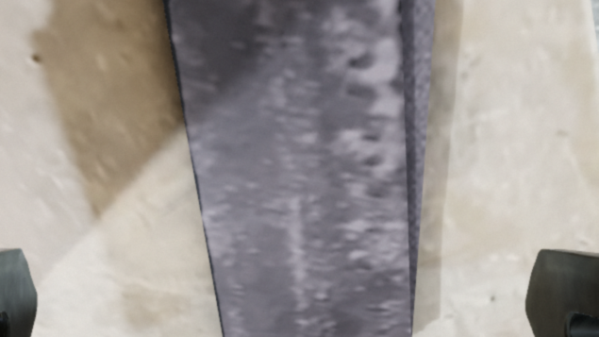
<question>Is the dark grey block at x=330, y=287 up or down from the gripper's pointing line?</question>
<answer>down</answer>
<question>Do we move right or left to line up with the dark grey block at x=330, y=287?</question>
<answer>right</answer>
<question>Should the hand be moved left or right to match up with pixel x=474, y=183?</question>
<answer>right</answer>
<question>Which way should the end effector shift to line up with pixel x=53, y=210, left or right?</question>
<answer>left</answer>
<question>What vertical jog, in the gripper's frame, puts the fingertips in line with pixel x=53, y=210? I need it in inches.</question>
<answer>down 0.8 inches</answer>
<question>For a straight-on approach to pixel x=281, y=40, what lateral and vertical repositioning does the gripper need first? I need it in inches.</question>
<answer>right 0.1 inches, then up 1.4 inches</answer>
